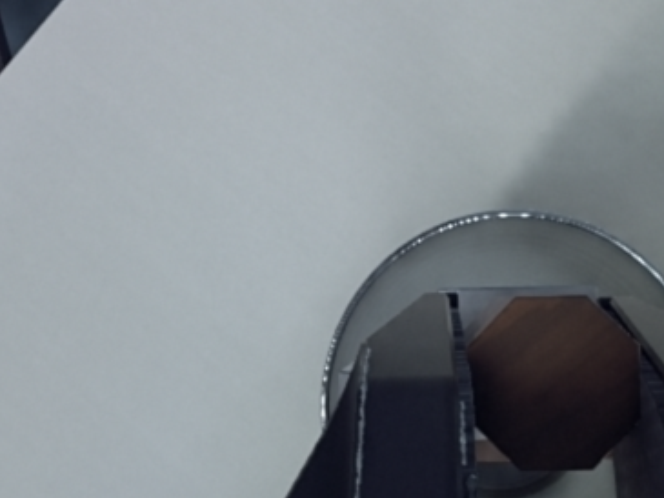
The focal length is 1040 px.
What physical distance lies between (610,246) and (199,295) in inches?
4.56

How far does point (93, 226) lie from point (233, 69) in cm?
5.1

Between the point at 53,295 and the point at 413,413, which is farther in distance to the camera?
the point at 53,295

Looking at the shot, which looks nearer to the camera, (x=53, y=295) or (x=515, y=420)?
(x=515, y=420)

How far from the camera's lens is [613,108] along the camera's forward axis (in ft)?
0.798

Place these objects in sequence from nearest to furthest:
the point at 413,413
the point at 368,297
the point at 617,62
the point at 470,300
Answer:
the point at 413,413 < the point at 470,300 < the point at 368,297 < the point at 617,62

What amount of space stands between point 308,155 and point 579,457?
6.84 inches

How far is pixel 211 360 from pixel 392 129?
0.226 feet

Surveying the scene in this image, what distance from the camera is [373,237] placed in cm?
24.6

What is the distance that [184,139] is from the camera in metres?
0.254

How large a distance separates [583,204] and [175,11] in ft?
0.364

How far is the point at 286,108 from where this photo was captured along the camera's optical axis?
0.253 metres

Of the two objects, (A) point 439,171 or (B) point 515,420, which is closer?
(B) point 515,420

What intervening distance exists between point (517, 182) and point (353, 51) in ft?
0.168

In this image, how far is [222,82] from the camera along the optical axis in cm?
25.5

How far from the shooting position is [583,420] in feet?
0.272

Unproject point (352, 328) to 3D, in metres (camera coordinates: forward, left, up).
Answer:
(0.167, -0.003, -0.013)

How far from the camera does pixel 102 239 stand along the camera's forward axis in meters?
0.253

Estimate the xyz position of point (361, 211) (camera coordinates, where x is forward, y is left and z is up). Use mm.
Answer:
(247, -7, 9)

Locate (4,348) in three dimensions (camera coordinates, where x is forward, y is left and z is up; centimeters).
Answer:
(25.2, 7.7, -2.3)

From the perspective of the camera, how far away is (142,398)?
9.71 inches

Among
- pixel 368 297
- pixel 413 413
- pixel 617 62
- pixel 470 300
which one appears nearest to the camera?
pixel 413 413

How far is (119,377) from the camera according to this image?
24.8cm
